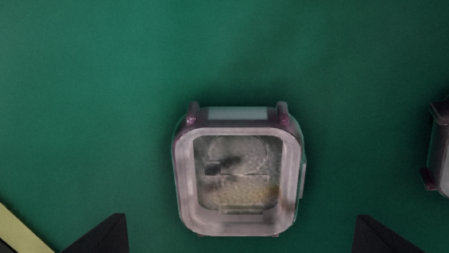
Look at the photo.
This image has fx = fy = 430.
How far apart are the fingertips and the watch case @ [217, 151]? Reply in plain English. 2.2 cm.
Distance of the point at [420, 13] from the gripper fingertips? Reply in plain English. The fingertips are 7.0 cm from the point at [420, 13].
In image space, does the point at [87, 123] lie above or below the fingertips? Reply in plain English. The point at [87, 123] appears above the fingertips in the picture.
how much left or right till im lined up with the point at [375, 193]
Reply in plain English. About 4.4 cm right.
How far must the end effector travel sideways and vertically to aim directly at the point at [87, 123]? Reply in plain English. 4.4 cm left and 2.1 cm up, then it's aligned.
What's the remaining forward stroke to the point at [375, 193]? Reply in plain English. That'd be 2.6 cm.
